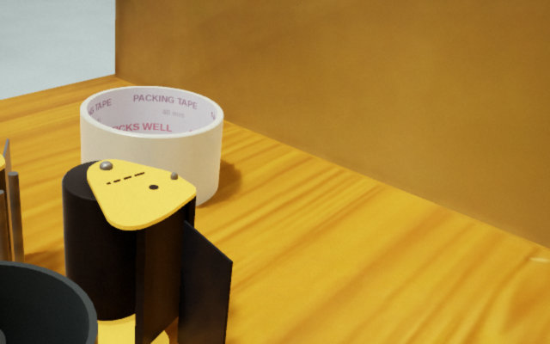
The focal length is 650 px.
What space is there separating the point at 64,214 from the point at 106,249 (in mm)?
23

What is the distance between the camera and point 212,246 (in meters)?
0.231

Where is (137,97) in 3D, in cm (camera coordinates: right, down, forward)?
(-8.9, -4.8, 41.8)

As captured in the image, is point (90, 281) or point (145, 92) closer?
point (90, 281)

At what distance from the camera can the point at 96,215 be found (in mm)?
253

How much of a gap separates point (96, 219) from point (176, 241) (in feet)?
0.107

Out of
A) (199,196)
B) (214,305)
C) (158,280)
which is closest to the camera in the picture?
(214,305)

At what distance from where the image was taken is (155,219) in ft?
0.769

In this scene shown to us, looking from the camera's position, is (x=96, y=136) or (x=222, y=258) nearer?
(x=222, y=258)

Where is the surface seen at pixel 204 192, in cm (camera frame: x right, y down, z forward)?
(-4.2, 1.2, 38.3)

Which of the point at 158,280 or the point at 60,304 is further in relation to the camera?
the point at 158,280

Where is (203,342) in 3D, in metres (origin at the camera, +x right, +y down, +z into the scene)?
(-0.028, 0.066, 0.251)

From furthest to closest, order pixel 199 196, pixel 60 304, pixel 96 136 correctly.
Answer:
pixel 199 196 > pixel 96 136 > pixel 60 304

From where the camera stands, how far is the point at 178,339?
26.8cm

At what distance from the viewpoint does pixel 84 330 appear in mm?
209

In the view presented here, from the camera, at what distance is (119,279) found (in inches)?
10.56

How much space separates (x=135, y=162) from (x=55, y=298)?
144mm

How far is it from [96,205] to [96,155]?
11.7 centimetres

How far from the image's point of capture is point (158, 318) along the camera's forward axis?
26.7 cm

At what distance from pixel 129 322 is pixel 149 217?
0.224 ft

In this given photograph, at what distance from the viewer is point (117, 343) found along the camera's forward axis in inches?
10.52

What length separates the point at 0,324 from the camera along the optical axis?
228mm

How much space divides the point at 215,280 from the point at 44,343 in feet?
0.211
